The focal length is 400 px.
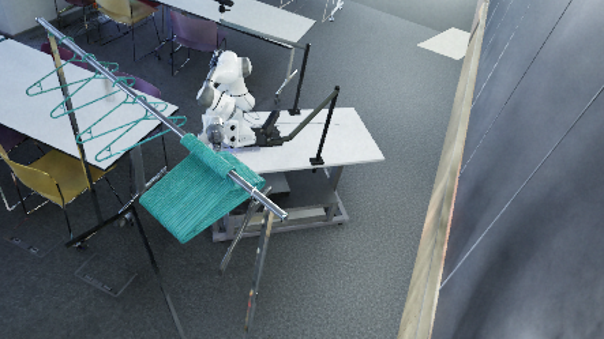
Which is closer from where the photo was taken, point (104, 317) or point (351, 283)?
point (104, 317)

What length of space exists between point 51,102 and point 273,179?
1.58m

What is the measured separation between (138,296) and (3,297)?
77.2cm

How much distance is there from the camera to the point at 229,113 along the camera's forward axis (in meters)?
1.85

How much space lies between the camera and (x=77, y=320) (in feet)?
8.05

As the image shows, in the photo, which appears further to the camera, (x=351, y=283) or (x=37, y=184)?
(x=351, y=283)

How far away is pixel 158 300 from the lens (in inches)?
103.56

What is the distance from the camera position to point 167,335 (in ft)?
8.14

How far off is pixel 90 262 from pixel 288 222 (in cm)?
139.2

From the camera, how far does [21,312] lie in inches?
95.77

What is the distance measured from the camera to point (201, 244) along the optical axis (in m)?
2.99

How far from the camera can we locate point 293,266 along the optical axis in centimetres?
299.1

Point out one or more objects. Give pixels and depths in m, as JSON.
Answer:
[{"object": "yellow chair", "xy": [41, 173], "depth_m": 2.284}, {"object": "metal clothes rail", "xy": [272, 207], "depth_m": 1.267}]

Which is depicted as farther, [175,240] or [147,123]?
[175,240]

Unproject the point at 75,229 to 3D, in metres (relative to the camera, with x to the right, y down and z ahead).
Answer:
(-1.614, 0.428, 2.894)

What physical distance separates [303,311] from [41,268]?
1.74m

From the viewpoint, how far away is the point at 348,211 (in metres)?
3.48

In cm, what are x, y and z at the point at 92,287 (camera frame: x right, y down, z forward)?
(-135.3, 76.5, 261.2)
